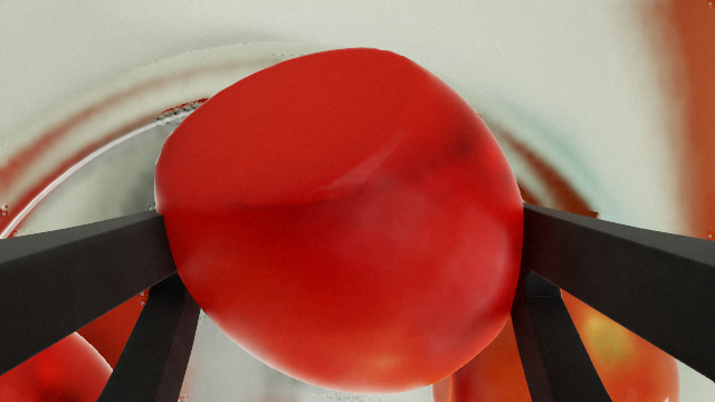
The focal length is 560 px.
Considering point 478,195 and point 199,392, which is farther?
point 199,392

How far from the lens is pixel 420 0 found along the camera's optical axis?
0.104m

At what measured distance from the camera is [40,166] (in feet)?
0.524

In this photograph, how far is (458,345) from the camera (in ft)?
0.311

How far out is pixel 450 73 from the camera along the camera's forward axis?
15.0 cm

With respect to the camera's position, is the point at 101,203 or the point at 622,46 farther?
the point at 101,203

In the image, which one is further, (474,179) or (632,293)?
(474,179)

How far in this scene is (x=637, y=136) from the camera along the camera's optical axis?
0.397 feet

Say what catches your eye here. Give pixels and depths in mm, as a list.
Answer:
- red tomato [335, 164]: 74 mm

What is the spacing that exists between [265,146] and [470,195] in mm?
30

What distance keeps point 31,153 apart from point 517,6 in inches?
5.28

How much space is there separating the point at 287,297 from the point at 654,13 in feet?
0.217

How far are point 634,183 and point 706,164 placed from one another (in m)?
0.030

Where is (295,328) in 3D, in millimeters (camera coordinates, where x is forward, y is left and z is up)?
(85, 9, -19)

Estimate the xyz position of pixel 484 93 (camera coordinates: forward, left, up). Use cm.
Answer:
(15.4, -3.5, 3.0)

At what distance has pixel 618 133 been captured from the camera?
0.412ft

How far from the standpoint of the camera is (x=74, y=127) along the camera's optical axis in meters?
0.156

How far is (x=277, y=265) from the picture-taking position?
78mm
